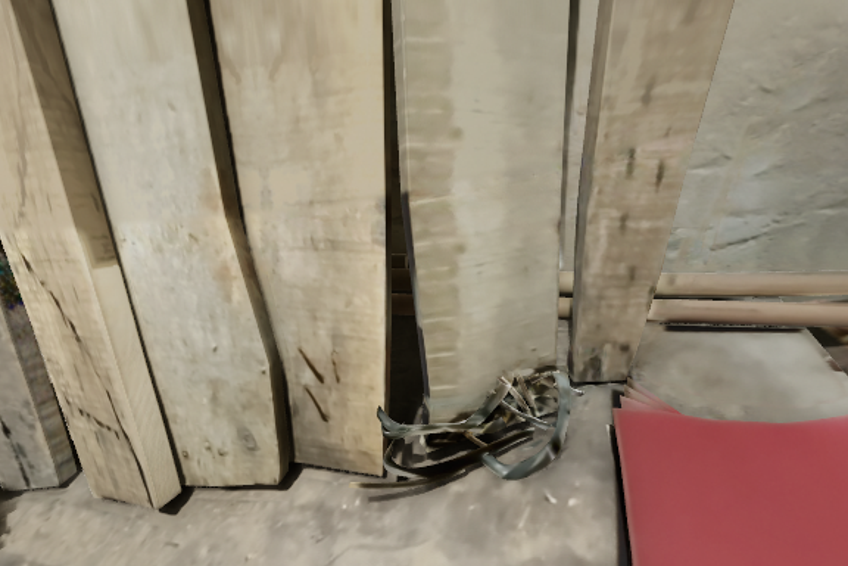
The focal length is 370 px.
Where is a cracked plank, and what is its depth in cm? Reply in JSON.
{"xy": [9, 117], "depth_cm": 21.0}
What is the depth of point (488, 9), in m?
0.212
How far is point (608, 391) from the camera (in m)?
0.344
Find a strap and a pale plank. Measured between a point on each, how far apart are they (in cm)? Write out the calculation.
Strap: at (558, 435), depth ≈ 29.3 cm
Pale plank: at (177, 245), depth ≈ 23.6 cm
Difference in the image plane ≈ 29.5 cm
Depth difference = 29.3 − 23.6 = 5.7 cm
Distance = √(difference in the image plane² + depth difference²) = √(29.5² + 5.7²) = 30.0 cm
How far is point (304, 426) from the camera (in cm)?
28.6
